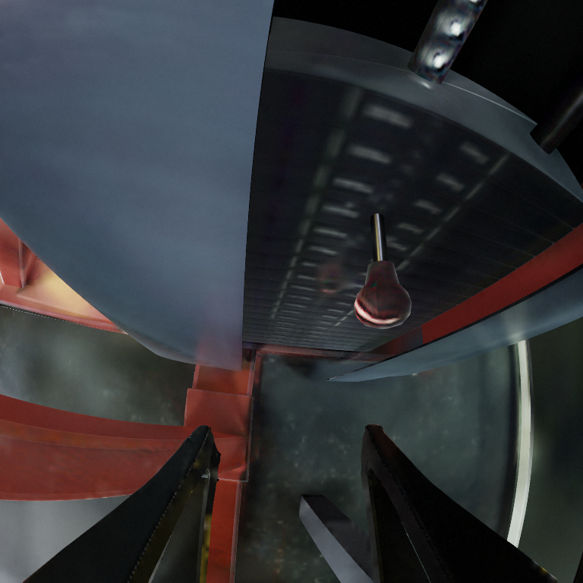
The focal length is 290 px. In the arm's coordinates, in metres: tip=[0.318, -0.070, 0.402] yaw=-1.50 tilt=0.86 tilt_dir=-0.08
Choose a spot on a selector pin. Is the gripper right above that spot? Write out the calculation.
Selector pin: pixel (378, 302)
Going straight down, the gripper lands at: (251, 412)
Gap right in the image ≈ 0.043 m
Gap up in the image ≈ 0.055 m
Image right, in the arm's axes = (cos(yaw), sin(yaw)) = (cos(-1.50), sin(-1.50)) = (0.071, -0.997)
Image up, in the arm's axes = (-sin(yaw), cos(yaw)) = (0.997, 0.071)
Move = gap right · image right + gap up · image up = 0.043 · (0.071, -0.997) + 0.055 · (0.997, 0.071) = (0.058, -0.039) m
Target = tip + move = (0.318, -0.070) + (0.058, -0.039) = (0.376, -0.109) m
Distance to move = √(0.058² + (-0.039)²) = 0.070 m
Lined up (within 0.02 m)? 0.070 ≥ 0.02, so no
